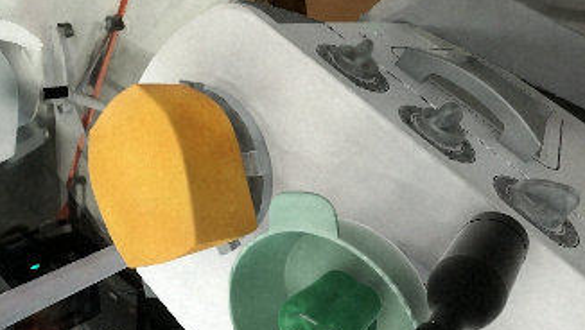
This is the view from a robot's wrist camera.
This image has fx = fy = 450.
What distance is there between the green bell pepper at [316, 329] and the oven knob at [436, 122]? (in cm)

15.0 centimeters.

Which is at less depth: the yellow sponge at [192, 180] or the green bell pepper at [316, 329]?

The green bell pepper.

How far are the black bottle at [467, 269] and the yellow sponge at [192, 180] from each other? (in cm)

16.1 centimeters.

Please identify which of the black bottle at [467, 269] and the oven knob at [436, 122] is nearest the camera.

The black bottle.

